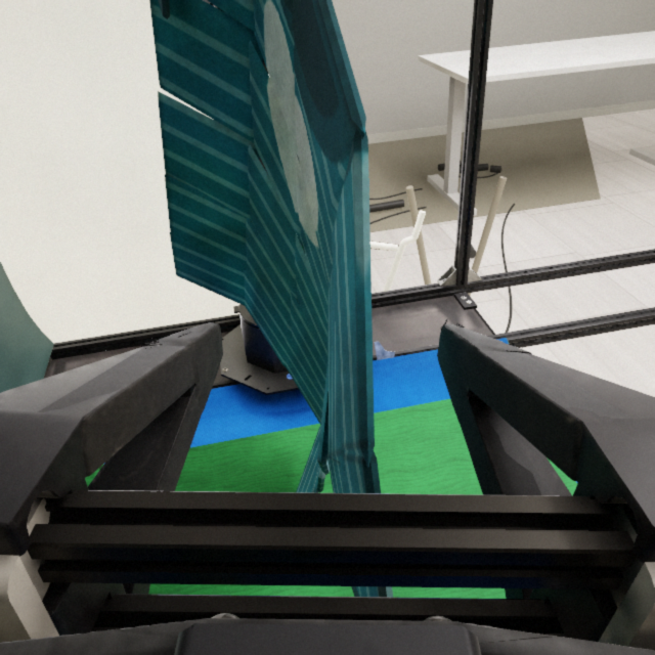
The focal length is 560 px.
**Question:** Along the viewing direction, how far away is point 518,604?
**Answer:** The depth is 103 millimeters.

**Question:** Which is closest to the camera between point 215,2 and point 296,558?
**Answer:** Point 296,558 is the nearer one.

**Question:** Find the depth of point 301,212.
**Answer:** Roughly 338 millimeters.

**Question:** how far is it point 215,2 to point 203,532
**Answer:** Straight line: 334 millimeters.

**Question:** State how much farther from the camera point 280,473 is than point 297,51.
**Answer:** Point 280,473 is 340 millimeters farther back.

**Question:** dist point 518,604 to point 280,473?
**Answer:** About 482 millimeters, straight-line.

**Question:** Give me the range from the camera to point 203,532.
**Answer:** Roughly 81 millimeters.

